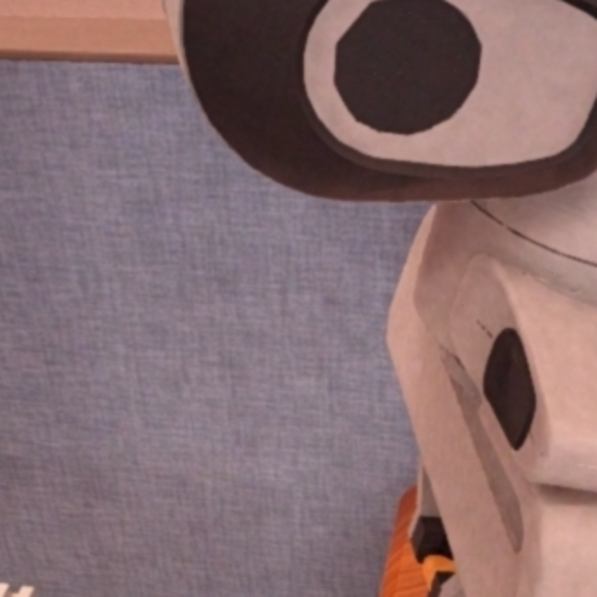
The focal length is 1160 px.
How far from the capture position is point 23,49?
1.860 feet

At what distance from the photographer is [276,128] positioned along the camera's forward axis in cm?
26.7

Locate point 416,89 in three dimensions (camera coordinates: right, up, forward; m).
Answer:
(0.026, 0.046, 0.260)

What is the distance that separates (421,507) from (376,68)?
0.227m

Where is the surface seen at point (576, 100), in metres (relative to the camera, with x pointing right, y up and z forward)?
(0.064, 0.045, 0.268)

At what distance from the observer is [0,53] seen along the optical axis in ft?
1.869

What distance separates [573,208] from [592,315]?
0.030 metres

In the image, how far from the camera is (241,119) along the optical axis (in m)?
0.271

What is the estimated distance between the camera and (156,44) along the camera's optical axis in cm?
56.0

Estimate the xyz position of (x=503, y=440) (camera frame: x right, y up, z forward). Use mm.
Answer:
(58, -40, 324)

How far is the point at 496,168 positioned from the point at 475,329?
69 millimetres

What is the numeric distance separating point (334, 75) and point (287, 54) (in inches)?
0.45

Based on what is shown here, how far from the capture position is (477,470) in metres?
0.366

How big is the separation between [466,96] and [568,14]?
0.027 m

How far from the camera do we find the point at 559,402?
0.960 feet

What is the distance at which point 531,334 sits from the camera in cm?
30.6

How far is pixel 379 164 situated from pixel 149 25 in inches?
13.58

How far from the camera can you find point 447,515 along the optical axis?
15.13 inches
